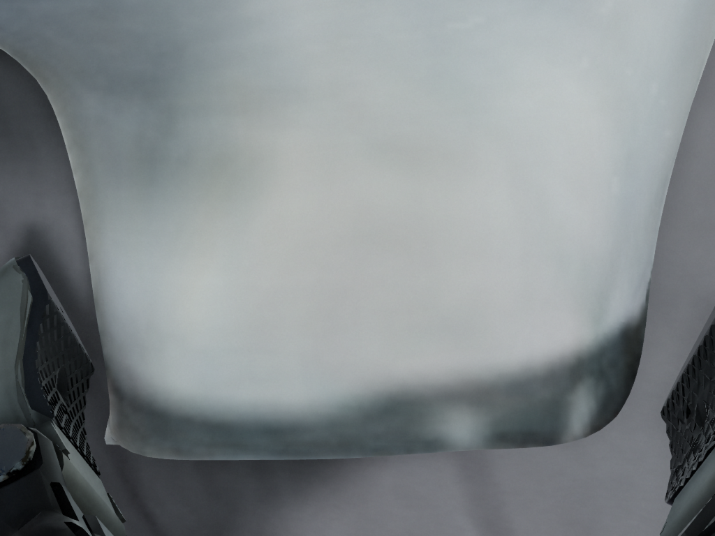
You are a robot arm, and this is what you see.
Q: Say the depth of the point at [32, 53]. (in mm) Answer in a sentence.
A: Along the camera's viewing axis, the point at [32, 53] is 98 mm out.
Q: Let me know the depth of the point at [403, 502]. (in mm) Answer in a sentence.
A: From the viewpoint of this photo, the point at [403, 502] is 188 mm away.
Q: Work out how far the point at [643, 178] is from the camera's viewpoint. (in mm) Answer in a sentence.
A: The distance from the camera to the point at [643, 178] is 86 mm.
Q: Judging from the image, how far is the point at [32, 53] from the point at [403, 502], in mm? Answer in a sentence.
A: distance from the point at [32, 53] to the point at [403, 502] is roughly 146 mm
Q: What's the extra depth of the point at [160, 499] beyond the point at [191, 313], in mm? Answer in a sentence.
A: Behind the point at [191, 313], at a greater camera distance, sits the point at [160, 499], by 86 mm.
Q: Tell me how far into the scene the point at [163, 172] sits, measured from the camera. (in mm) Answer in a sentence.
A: In camera coordinates, the point at [163, 172] has a depth of 92 mm.
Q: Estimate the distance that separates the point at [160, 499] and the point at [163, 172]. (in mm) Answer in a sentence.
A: The real-world distance between the point at [160, 499] and the point at [163, 172] is approximately 127 mm.
